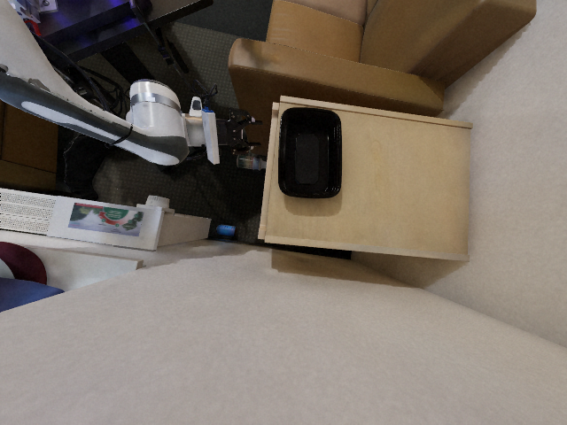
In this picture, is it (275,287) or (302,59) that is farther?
(302,59)

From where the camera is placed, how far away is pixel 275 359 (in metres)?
0.163

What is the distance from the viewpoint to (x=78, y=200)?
1.651 feet

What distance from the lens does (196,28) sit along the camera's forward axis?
4.086 feet

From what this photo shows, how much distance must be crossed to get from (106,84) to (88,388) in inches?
72.31

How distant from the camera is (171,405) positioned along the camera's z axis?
0.363 feet

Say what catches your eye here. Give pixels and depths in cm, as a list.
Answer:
- spray bottle (253,161): 109.5 cm
- black tray (308,170): 43.0 cm

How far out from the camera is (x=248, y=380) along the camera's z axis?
0.448 feet

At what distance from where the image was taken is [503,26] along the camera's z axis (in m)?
0.396

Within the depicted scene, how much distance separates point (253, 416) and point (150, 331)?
0.137m

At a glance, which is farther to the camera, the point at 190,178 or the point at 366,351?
the point at 190,178

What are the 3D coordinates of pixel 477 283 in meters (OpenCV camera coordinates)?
(0.479, 0.177, 0.410)

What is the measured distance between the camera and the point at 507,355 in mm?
230

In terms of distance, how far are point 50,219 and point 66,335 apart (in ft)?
2.000

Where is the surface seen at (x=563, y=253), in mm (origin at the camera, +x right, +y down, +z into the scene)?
(501, 74, 297)

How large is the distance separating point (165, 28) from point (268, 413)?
206.5 centimetres

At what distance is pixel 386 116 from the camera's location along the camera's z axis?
0.460 meters

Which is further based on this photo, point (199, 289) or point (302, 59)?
point (302, 59)
